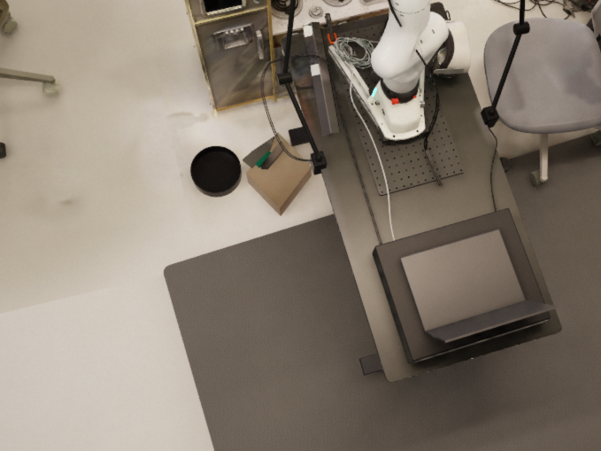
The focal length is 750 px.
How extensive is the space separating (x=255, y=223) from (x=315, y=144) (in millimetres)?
803

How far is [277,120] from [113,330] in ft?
3.631

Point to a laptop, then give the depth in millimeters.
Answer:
[461, 299], 2246 millimeters

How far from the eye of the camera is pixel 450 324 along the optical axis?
2.202 meters

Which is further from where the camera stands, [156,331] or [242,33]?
[156,331]

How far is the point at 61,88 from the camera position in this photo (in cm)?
331.9

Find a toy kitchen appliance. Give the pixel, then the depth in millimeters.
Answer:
[204, 2], 2475 millimeters

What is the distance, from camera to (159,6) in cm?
343.6

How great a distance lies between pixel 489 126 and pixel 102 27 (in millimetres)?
1833

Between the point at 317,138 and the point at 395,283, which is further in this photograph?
the point at 317,138

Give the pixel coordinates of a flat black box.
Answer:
(422, 349)

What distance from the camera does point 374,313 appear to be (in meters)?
2.338

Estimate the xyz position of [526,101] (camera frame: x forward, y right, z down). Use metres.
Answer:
(2.790, 0.849, -0.467)

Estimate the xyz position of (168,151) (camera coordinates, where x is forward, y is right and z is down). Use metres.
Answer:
(3.238, -0.558, -0.312)

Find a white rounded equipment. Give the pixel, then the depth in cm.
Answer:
(462, 50), 241.1 cm

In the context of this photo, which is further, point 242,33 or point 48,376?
point 48,376

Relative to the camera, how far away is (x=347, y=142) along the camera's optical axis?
8.193ft

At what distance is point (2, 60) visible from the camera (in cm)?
335.5

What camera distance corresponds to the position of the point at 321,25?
279.8cm

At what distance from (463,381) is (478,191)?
0.895 m

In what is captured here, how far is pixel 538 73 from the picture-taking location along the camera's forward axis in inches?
111.10
